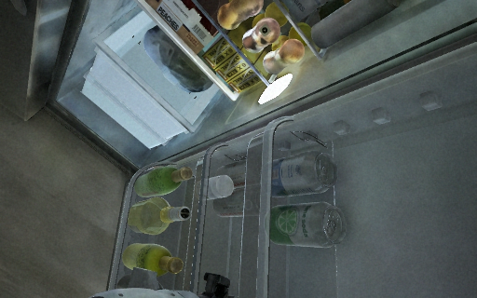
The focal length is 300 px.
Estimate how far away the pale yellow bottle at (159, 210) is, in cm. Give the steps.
Real span ≈ 8.4 cm
Opposite edges: (159, 197), (159, 233)
Span in the image = 233 - 197 = 36 px
Distance from the camera = focal length · real span / span in the image = 300 · 8.4 / 36 = 70.0 cm
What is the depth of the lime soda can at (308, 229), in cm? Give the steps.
Real span ≈ 6.3 cm
Opposite edges: (308, 203), (308, 246)
Span in the image = 246 - 203 = 43 px
Distance from the camera = focal length · real span / span in the image = 300 · 6.3 / 43 = 44.0 cm
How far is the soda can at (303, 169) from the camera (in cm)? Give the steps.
Real span ≈ 6.4 cm
Opposite edges: (301, 152), (306, 194)
Span in the image = √((306 - 301)² + (194 - 152)²) = 42 px
Distance from the camera = focal length · real span / span in the image = 300 · 6.4 / 42 = 45.7 cm
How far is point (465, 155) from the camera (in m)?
0.350
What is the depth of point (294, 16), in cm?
61.2
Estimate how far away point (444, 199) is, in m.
0.357
